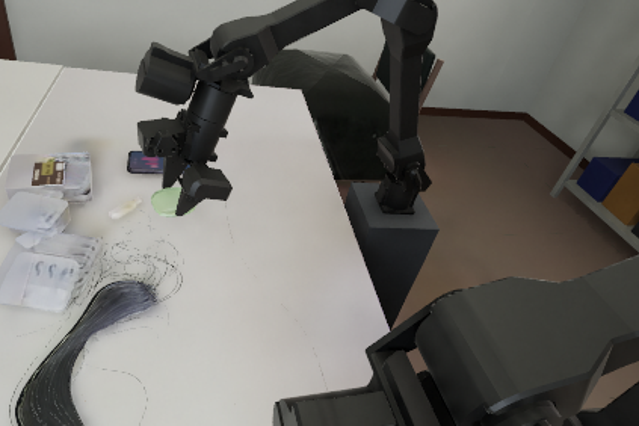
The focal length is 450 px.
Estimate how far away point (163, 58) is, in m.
0.570
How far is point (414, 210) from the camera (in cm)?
88.8
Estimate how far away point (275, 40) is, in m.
0.588
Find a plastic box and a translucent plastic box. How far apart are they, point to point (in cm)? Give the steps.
Plastic box: pixel (26, 209), depth ≈ 66.7 cm
Translucent plastic box: pixel (83, 248), depth ≈ 64.3 cm
Difference in the image plane ≈ 11.0 cm
Depth difference = 66.7 - 64.3 = 2.4 cm
Distance = √(difference in the image plane² + depth difference²) = √(11.0² + 2.4²) = 11.3 cm
